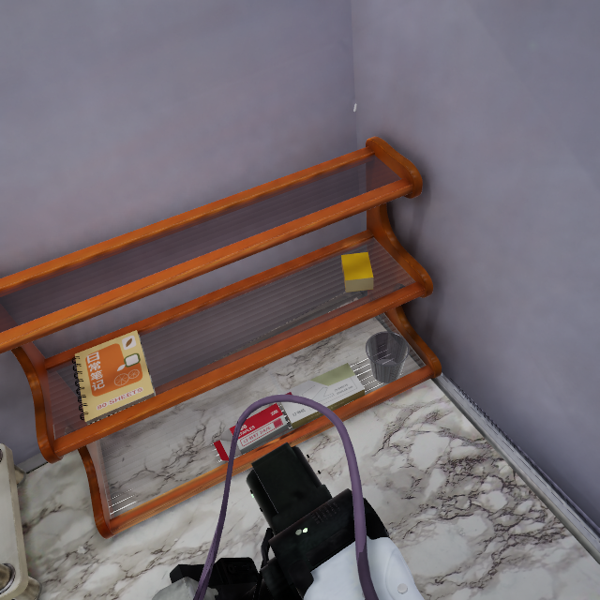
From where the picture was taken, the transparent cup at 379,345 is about 71 centimeters away.
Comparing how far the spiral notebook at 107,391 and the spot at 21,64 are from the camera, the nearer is the spot at 21,64.
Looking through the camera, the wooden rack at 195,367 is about 59 centimeters away.
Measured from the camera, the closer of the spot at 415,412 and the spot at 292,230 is the spot at 292,230.
